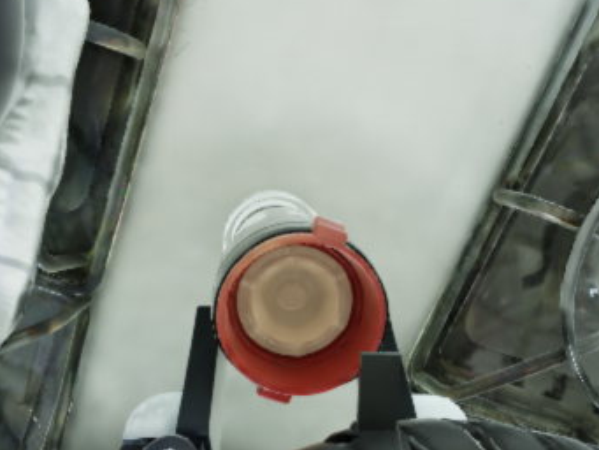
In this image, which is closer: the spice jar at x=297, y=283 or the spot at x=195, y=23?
the spice jar at x=297, y=283
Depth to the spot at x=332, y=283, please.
12.2 cm
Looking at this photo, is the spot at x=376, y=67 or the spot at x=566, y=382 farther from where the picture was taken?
the spot at x=566, y=382
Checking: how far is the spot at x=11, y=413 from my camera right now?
28.3 cm
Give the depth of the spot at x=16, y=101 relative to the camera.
18.8 cm
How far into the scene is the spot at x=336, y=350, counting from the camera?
12.1 cm
